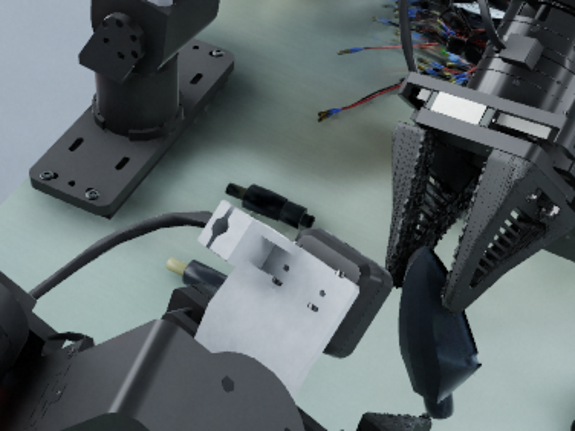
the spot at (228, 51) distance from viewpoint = 86.9 centimeters
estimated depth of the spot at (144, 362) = 32.0 centimeters
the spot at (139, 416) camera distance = 30.9 centimeters
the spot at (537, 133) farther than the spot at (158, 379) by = 17.6 centimeters
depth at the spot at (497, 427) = 66.7 centimeters
